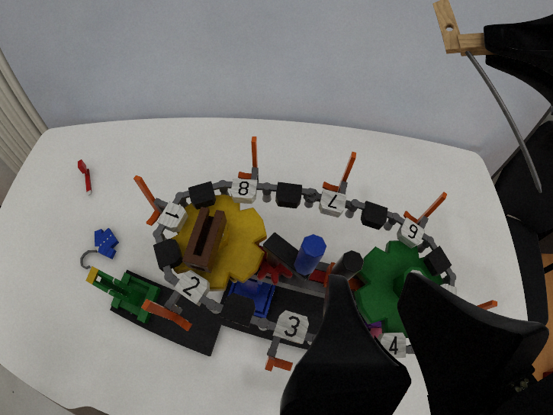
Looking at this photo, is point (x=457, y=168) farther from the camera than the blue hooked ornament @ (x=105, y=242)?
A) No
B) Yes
B

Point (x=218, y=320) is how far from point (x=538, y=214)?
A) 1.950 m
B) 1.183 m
B

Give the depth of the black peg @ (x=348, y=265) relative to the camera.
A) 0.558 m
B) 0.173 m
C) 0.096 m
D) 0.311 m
B

